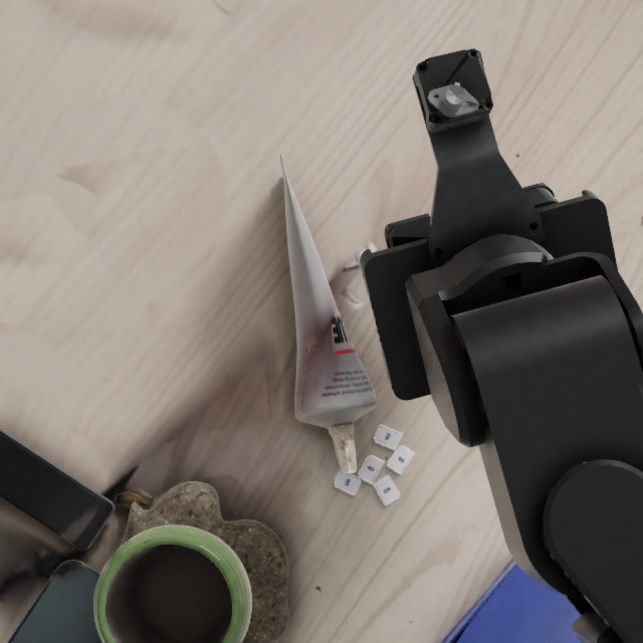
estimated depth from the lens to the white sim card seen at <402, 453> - 83.6 cm.
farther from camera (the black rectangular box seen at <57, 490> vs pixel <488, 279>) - The black rectangular box seen at <57, 490>.
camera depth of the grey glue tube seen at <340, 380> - 79.9 cm.
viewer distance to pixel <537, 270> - 65.9 cm.
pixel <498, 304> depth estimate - 63.3 cm.
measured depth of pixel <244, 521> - 82.4 cm.
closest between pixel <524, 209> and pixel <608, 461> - Pixel <608, 461>.
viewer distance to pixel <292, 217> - 79.4 cm.
